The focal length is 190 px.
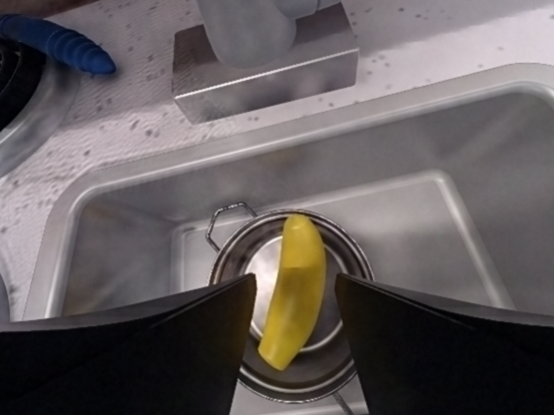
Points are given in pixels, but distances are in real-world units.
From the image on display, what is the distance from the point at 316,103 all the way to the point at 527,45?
103 mm

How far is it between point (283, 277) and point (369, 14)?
16.4 centimetres

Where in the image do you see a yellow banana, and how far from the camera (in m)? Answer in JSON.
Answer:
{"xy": [284, 337], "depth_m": 0.103}

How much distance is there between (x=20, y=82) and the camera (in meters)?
0.132

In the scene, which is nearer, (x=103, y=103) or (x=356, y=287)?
(x=356, y=287)

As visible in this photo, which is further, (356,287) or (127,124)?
(127,124)

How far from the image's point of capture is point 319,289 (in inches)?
4.32

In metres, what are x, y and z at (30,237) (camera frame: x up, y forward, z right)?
(-0.016, 0.114, -0.128)

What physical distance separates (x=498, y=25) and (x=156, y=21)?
21.8 cm

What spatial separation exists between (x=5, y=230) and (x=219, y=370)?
15.2 centimetres

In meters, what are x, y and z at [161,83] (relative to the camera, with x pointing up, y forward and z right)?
(0.080, 0.130, -0.071)

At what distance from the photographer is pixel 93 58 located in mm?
132

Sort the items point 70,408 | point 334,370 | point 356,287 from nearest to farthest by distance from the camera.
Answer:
point 70,408
point 356,287
point 334,370

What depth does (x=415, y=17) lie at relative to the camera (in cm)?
10.1

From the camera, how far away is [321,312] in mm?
128

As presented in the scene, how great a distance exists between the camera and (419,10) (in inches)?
3.99

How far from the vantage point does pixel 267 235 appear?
0.491 feet

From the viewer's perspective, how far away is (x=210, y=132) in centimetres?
10.9
